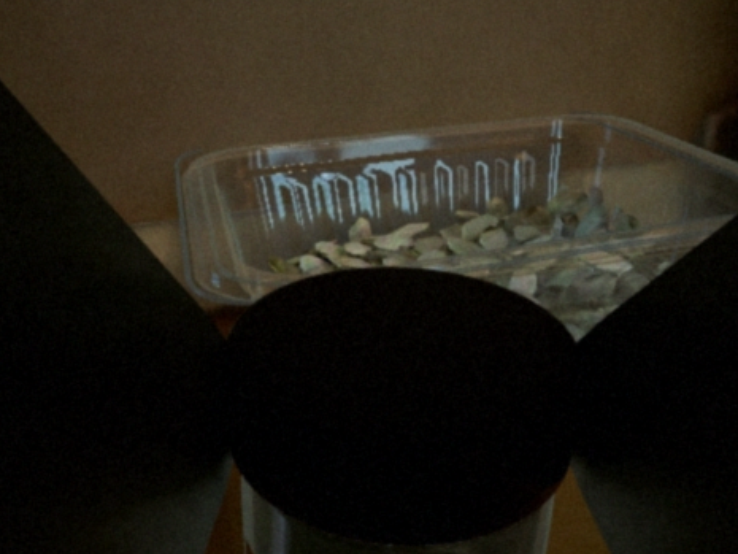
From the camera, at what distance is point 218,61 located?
0.303 metres

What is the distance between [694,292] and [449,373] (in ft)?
0.107

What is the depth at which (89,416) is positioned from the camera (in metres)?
0.052

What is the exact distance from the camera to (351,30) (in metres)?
0.313

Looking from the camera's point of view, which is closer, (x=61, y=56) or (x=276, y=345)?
(x=276, y=345)

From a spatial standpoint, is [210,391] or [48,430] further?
[210,391]

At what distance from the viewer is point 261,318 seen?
0.100 metres

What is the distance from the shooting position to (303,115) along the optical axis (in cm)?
31.9

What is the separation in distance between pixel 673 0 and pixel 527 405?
1.044ft

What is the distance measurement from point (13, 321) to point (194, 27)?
0.911ft

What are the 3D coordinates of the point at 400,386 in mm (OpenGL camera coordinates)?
(4, -12, -87)

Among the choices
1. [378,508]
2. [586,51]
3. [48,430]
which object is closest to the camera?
[48,430]

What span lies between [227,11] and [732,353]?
0.276 metres

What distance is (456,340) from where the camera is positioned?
97 millimetres

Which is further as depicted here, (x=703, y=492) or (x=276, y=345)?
(x=276, y=345)

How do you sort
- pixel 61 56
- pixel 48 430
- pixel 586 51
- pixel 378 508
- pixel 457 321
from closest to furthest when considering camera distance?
pixel 48 430 → pixel 378 508 → pixel 457 321 → pixel 61 56 → pixel 586 51

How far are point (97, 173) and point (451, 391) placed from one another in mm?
255

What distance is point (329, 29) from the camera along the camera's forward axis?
31.0cm

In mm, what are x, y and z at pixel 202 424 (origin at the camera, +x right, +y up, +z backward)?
(-18, -16, -81)

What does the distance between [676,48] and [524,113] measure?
79mm

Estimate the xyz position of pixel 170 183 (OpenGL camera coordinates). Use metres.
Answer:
(-0.081, 0.038, -0.315)

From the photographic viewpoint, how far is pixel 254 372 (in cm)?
8.8

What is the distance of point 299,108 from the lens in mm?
318
